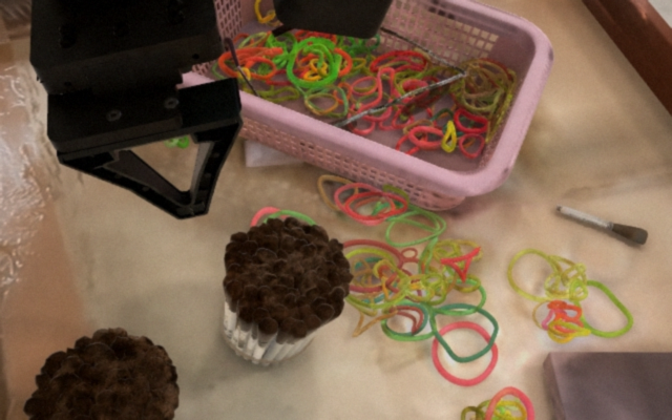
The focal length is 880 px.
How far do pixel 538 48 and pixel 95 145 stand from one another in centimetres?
33.7

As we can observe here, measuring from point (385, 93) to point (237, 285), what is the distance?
0.721ft

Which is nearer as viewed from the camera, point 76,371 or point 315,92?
point 76,371

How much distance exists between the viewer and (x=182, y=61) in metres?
0.306

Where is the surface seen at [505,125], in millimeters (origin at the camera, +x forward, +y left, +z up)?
(512, -98, 49)

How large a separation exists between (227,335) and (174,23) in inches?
8.13

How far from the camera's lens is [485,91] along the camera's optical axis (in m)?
0.598

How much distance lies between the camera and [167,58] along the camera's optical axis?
0.303 metres

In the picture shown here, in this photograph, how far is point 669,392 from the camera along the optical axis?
46.3 centimetres

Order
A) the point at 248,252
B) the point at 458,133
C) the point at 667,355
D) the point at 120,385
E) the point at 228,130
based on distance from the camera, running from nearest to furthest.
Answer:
1. the point at 228,130
2. the point at 120,385
3. the point at 248,252
4. the point at 667,355
5. the point at 458,133

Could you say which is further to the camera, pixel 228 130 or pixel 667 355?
pixel 667 355

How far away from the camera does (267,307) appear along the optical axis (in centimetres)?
41.7

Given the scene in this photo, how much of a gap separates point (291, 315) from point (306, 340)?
0.034 m

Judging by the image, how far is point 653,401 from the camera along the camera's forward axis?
45.8 centimetres

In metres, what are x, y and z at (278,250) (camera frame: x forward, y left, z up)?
(0.439, 0.028, -0.020)

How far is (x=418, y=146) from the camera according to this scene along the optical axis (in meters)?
0.566

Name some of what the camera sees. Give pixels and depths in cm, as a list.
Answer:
- pink basket (428, 185): 48.1 cm
- yellow rubber band (534, 298): 50.4 cm
- coloured rubber bands (364, 295): 48.4 cm

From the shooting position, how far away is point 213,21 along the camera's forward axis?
0.301m
